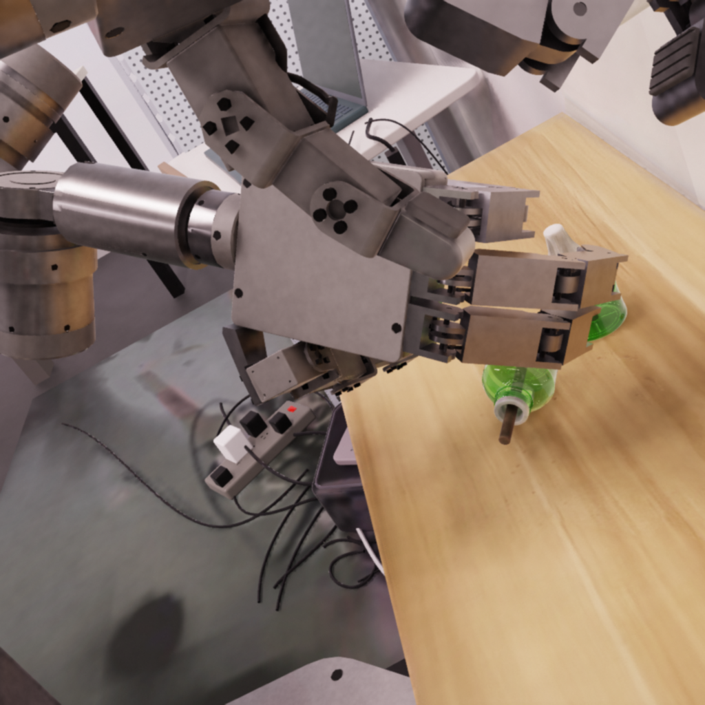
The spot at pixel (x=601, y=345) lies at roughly 606 mm from the camera.
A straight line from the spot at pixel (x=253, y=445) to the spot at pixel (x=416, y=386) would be 1410 mm long.
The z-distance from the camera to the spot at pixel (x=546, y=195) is 815 mm.
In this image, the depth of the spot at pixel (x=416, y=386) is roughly 675 mm.
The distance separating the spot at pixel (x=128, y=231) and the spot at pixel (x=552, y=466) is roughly 277 mm.
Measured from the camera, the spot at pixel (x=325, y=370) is 499 mm away.
